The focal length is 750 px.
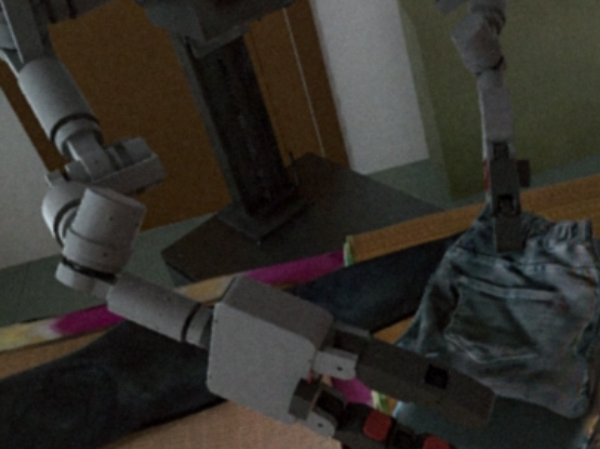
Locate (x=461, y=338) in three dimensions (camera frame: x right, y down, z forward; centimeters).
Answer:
(21.5, 15.2, 98.0)

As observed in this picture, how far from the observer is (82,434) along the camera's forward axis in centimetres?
118.9

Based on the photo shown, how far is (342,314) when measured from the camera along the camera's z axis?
1246mm

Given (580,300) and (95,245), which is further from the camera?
(580,300)

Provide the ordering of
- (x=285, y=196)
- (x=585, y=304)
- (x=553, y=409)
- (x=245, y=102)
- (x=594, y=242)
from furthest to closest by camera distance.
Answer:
(x=285, y=196)
(x=245, y=102)
(x=594, y=242)
(x=585, y=304)
(x=553, y=409)

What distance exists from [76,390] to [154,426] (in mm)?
172

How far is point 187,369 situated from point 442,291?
0.451 metres

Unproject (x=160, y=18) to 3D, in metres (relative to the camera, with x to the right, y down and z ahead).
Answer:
(-0.246, -0.369, 1.423)

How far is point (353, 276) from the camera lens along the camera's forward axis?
1307 millimetres

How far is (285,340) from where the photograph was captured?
76.5 cm

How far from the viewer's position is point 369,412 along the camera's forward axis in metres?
0.852

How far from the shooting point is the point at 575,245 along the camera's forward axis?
1.024 meters

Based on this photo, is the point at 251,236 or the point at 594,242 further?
the point at 251,236

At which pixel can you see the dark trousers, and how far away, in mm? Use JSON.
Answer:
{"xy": [83, 408], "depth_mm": 1231}

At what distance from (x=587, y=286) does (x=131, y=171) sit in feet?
2.118

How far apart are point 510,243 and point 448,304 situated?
0.415ft

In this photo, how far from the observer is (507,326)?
0.990m

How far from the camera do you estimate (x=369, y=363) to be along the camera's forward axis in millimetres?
748
